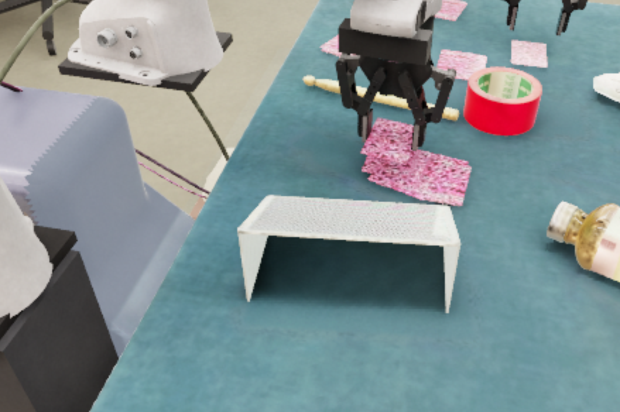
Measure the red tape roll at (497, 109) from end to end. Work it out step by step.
True size ≈ 9.7 cm
Edge pixels: (466, 94), (537, 108)
Size in pixels = sqrt((537 - 466)^2 + (108 - 94)^2) = 72 px
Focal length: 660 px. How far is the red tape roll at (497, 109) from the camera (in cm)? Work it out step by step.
Distance = focal length * true size / size in pixels = 660 * 9.7 / 72 = 88.9 cm
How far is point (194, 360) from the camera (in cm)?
60.1
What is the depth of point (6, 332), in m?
0.62
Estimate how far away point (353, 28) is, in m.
0.64
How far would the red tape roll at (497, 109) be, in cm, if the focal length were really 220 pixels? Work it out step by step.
Distance = focal length * true size / size in pixels = 220 * 9.7 / 72 = 29.6 cm
